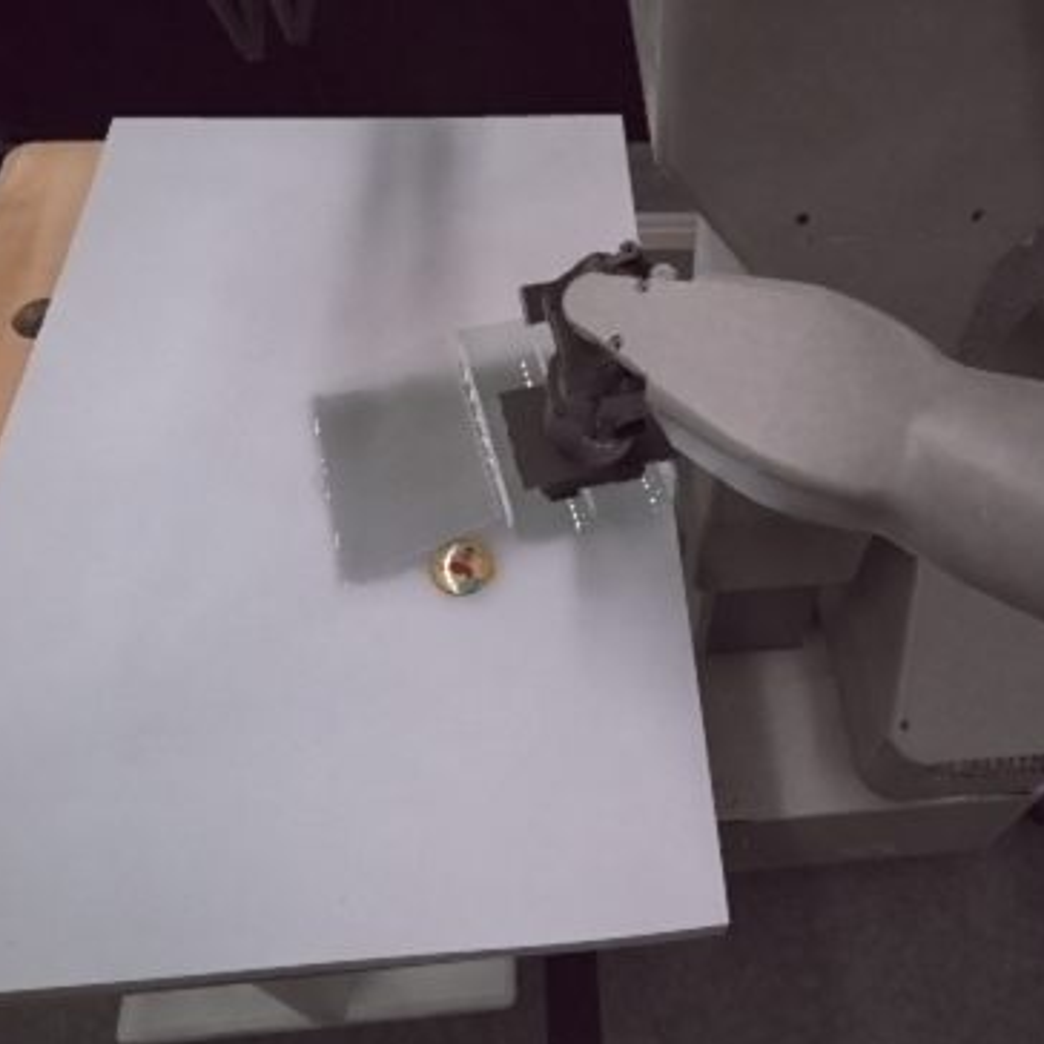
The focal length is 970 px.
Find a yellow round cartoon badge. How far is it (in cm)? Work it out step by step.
Pixel: (471, 560)
Edge pixels: (430, 567), (492, 567)
Span in pixels = 492 − 430 = 62 px
Physical span ≈ 4.3 cm
Distance from the camera = focal length × physical span ÷ span in pixels = 970 × 4.3 ÷ 62 = 67.3 cm
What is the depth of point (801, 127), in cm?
50.7
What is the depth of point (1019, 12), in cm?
46.8
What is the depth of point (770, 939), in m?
1.155
